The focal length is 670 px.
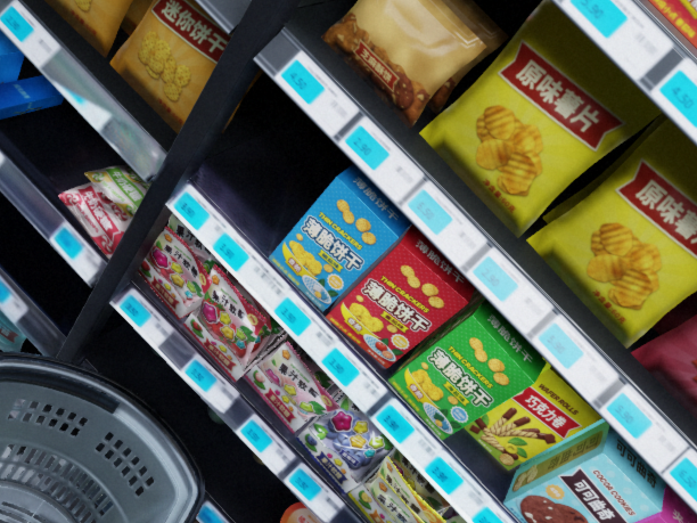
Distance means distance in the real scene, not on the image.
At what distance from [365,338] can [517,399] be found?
0.18m

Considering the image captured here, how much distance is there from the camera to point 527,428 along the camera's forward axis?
0.75m

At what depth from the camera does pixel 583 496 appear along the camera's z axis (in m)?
0.70

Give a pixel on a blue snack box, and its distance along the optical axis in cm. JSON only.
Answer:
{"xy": [330, 246], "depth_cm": 72.6}

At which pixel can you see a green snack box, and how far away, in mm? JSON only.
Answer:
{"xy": [468, 348], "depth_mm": 691}

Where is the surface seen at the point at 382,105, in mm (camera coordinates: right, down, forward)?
(33, -152, 651)

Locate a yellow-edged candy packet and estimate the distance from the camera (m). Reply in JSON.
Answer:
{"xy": [393, 508], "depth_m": 0.838}

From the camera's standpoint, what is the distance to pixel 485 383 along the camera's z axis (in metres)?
0.70

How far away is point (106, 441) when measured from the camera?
1.08 meters

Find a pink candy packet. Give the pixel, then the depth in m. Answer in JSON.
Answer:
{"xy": [301, 378], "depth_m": 0.856}

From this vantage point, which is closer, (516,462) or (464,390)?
(464,390)

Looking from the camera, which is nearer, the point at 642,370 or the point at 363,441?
the point at 642,370

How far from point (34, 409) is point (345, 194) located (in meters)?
0.67

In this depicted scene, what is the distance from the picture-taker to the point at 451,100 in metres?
0.74

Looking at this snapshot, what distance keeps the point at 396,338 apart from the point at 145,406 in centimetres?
49.6

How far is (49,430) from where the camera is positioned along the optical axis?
1.08m

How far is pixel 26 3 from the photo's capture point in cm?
80.5

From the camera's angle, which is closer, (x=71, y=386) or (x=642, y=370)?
(x=642, y=370)

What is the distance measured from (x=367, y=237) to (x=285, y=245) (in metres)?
0.11

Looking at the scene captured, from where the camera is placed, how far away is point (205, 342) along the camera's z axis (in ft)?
3.01

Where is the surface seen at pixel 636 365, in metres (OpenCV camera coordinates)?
(0.274, 0.099, 0.630)
